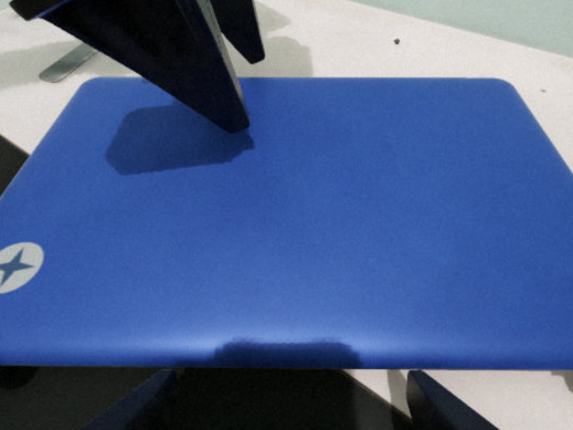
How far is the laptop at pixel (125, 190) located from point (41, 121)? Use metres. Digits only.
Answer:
0.122
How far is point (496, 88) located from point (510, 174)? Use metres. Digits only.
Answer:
0.071
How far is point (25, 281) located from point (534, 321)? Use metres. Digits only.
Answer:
0.180
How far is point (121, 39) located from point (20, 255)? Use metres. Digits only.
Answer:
0.090
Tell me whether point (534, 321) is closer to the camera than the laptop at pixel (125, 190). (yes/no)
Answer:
yes
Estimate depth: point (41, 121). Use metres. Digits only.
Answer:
0.219
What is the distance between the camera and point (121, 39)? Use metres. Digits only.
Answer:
0.110
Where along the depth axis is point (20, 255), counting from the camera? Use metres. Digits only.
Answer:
0.131
